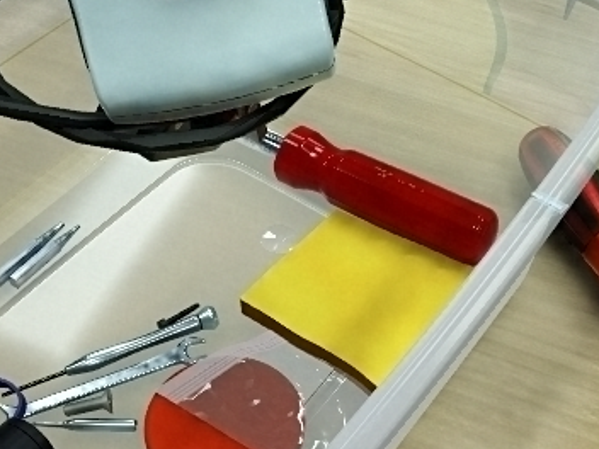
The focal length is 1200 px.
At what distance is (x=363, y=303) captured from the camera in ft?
1.679

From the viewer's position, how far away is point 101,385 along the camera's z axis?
497 millimetres

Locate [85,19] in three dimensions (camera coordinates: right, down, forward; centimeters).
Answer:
(-5.5, -5.3, 31.3)

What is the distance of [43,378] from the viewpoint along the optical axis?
499mm

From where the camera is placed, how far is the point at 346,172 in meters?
0.542

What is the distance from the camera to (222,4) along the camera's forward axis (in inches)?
12.23

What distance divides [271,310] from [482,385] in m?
0.094

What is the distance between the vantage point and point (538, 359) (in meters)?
0.509

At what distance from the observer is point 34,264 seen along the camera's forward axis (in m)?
0.535

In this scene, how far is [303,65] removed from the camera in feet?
1.023

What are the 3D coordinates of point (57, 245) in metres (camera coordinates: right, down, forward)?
(-0.106, 0.009, 0.543)

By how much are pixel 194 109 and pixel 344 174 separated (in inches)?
9.00

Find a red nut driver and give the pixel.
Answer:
(414, 199)

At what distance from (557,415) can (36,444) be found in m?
0.204

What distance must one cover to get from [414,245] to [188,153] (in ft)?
0.421
